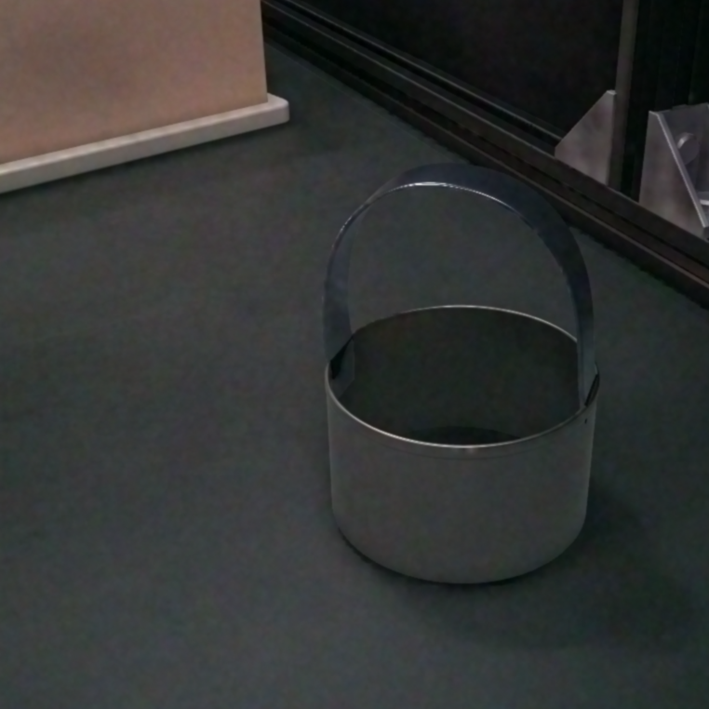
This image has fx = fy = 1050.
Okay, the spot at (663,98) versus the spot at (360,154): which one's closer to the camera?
spot at (663,98)
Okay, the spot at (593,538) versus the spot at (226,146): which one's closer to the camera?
spot at (593,538)
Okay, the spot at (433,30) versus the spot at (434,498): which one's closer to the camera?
spot at (434,498)
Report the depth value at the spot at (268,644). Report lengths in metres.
0.195
